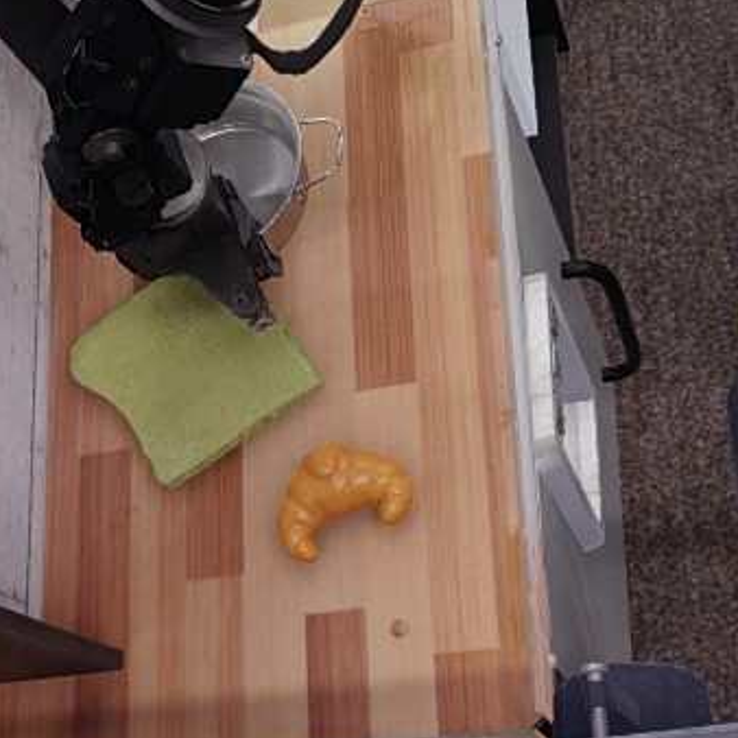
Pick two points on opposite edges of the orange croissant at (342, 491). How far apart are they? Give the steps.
Real size ≈ 6.4 cm
Edges: (277, 522), (401, 465)
Apparent size = √((401 - 277)² + (522 - 465)²) = 136 px
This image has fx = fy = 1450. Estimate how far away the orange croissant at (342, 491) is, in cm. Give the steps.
Depth = focal length × real size / apparent size = 1450 × 6.4 / 136 = 68.2 cm
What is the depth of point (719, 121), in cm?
126.1
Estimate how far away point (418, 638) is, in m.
0.650
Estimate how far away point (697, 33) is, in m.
1.294
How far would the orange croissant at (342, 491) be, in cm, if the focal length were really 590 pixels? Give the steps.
Depth = focal length × real size / apparent size = 590 × 6.4 / 136 = 27.8 cm
